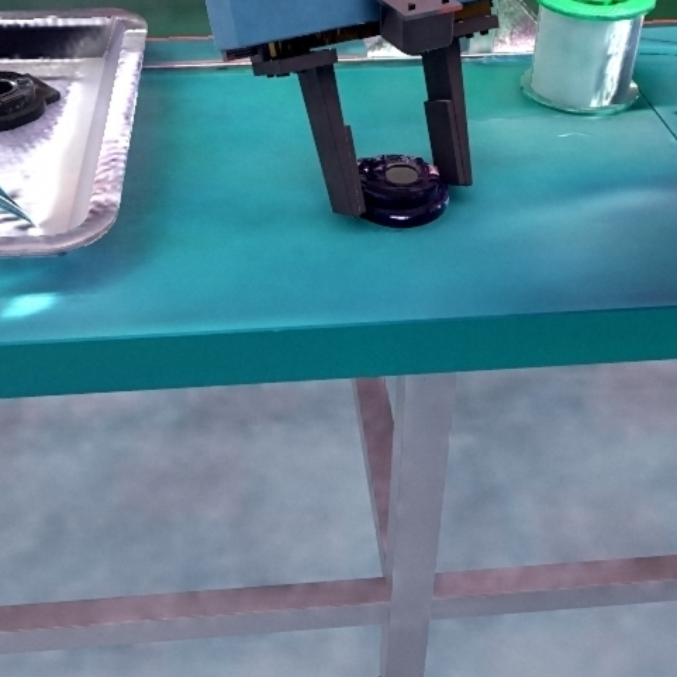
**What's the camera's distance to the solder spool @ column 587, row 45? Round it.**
53 cm

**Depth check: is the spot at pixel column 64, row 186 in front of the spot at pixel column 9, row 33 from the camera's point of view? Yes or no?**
yes

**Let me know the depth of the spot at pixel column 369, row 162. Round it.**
49 cm

